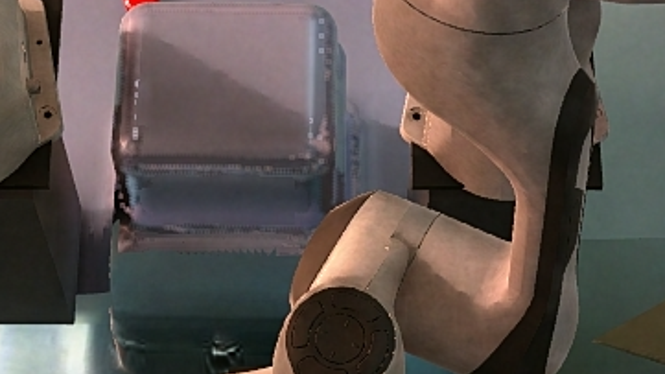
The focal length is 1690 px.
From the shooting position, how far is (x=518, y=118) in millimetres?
984

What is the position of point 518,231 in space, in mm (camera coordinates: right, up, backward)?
(114, -27, -1053)

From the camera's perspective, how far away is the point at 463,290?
3.625 feet

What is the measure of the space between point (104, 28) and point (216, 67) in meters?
0.44

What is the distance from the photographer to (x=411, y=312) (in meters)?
1.11

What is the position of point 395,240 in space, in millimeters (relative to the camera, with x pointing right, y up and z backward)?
(41, -35, -1115)

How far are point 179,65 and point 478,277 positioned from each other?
0.55 meters

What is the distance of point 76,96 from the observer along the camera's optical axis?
6.353 feet

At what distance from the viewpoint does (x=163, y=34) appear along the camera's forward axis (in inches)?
62.41

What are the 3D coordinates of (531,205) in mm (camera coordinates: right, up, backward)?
(120, -11, -1031)

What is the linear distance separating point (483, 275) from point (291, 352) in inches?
5.55

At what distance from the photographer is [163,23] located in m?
1.59

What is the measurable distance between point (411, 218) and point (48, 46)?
1.893ft

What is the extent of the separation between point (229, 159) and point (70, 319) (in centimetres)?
36.2

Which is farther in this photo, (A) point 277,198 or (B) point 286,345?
(A) point 277,198

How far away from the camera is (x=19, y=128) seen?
1502 mm

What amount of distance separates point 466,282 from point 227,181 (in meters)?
0.49

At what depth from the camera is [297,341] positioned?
1058 millimetres

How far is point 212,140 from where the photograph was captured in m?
1.54
